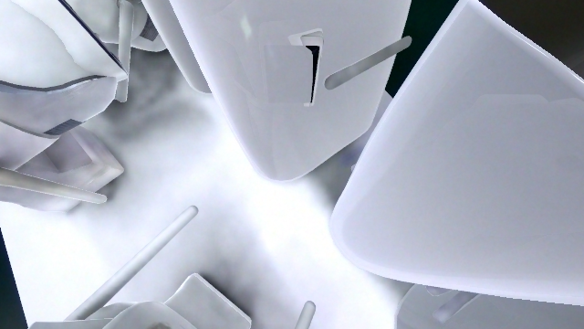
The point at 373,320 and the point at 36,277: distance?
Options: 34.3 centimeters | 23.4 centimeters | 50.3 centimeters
34.3 centimeters

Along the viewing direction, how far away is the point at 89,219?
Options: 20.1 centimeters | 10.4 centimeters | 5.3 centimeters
20.1 centimeters

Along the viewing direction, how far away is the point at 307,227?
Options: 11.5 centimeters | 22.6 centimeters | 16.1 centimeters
22.6 centimeters

